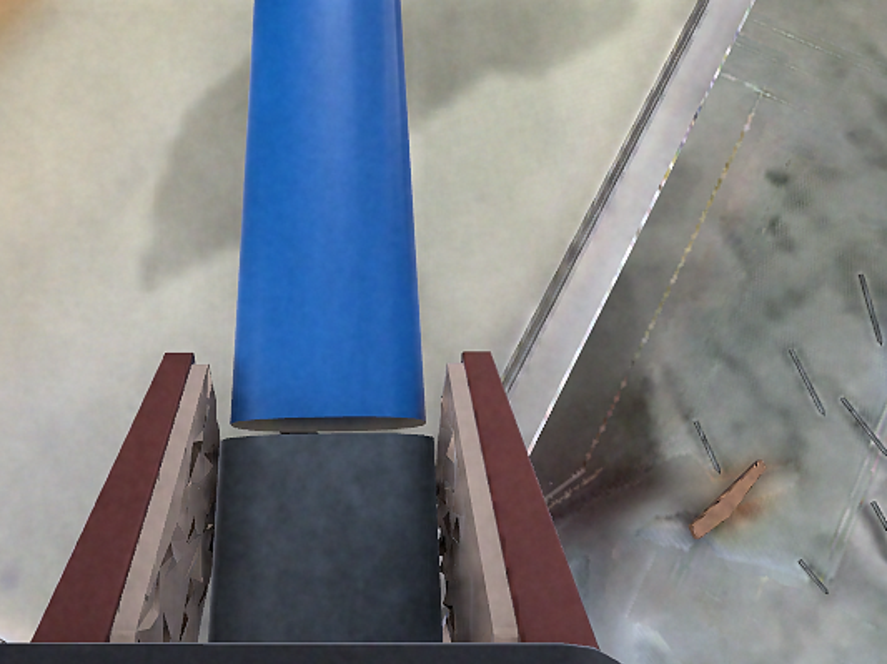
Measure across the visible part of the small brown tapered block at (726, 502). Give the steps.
True size: about 6.9 cm
Edge pixels: (692, 537), (765, 464)
Size in pixels = sqrt((765 - 692)^2 + (537 - 464)^2) = 103 px
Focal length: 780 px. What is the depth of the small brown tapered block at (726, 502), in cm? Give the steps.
Depth = focal length * true size / size in pixels = 780 * 6.9 / 103 = 52.3 cm
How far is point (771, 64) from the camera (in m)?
0.592
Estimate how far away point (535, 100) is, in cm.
14.8
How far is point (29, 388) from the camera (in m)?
0.137
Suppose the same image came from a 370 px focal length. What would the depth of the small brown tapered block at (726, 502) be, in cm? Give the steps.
Depth = focal length * true size / size in pixels = 370 * 6.9 / 103 = 24.8 cm
